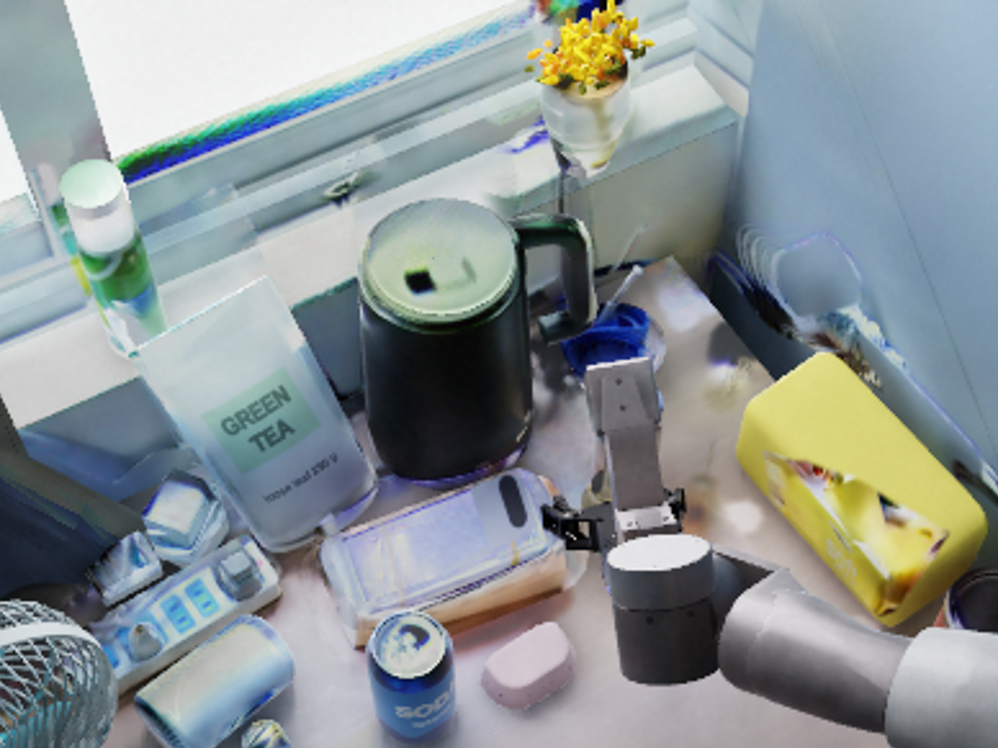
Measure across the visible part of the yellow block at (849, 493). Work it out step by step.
Physical size ≈ 12.8 cm
Edge pixels: (802, 536), (914, 437)
Size in the image = √((914 − 802)² + (536 − 437)²) = 149 px
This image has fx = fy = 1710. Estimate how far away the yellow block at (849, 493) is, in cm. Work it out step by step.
Depth = focal length × physical size / size in the image = 1710 × 12.8 / 149 = 146.9 cm
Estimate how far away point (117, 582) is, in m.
1.393
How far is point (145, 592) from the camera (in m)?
1.389
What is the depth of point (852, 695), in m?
0.975
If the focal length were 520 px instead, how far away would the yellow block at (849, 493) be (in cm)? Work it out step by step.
Depth = focal length × physical size / size in the image = 520 × 12.8 / 149 = 44.7 cm
